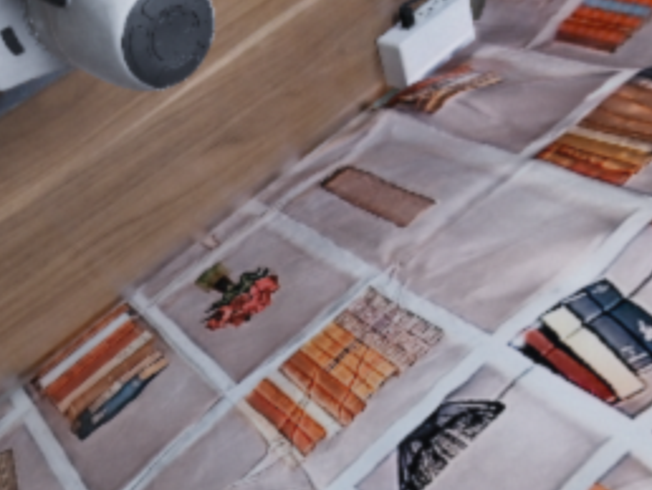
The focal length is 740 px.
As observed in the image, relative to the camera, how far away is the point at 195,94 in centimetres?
84.7

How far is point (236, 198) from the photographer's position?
938 mm

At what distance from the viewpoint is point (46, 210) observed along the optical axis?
2.541 feet

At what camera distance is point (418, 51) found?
3.263 ft

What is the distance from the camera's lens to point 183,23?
46.7 cm

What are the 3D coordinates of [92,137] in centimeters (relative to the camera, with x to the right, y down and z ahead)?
(-25.1, -11.5, 78.1)

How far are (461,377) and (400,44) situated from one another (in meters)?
0.491

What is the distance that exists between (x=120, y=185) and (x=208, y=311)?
0.174 metres

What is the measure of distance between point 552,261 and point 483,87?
315 millimetres

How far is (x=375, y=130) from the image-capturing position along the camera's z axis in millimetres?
981

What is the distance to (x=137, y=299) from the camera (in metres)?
0.880

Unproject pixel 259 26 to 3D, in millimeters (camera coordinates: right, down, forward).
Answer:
(-80, -256, 872)

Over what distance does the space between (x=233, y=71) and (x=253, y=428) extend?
1.380 feet

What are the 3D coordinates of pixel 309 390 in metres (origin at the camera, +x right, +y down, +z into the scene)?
(-0.017, 0.139, 0.700)

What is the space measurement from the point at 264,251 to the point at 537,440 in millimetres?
397

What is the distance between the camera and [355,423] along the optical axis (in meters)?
0.658

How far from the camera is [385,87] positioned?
1.044m
